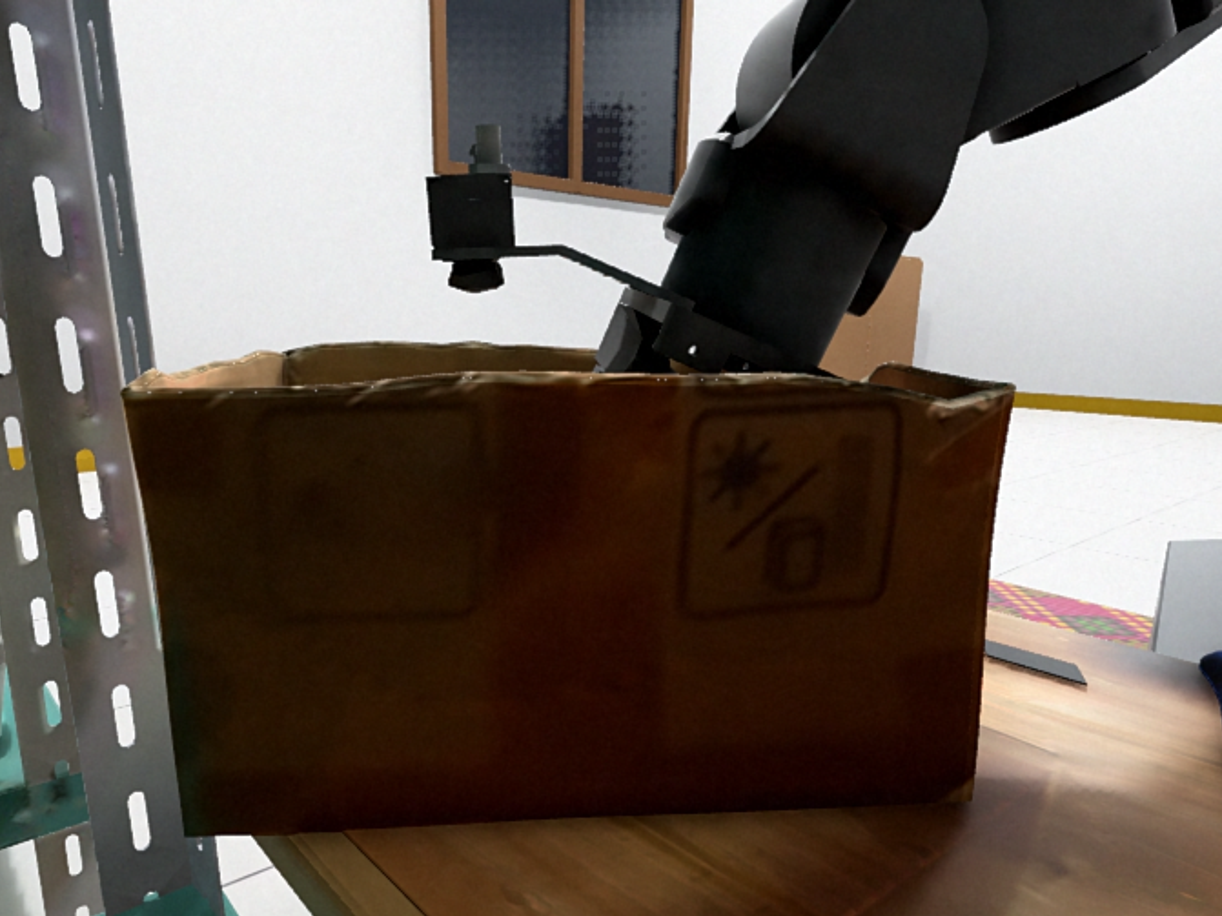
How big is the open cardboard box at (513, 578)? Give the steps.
Real size: about 22.0 cm
Endpoints: (156, 596), (992, 554)
Size in the image = sqrt((992 - 156)^2 + (596 - 554)^2) = 837 px
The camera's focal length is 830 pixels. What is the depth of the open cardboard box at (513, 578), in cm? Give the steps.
Depth = focal length * real size / size in the image = 830 * 22.0 / 837 = 21.8 cm
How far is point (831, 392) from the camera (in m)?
0.21
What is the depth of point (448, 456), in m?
0.20
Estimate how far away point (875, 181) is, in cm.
22.4
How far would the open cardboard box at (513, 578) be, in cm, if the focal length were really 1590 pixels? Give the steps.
Depth = focal length * real size / size in the image = 1590 * 22.0 / 837 = 41.8 cm
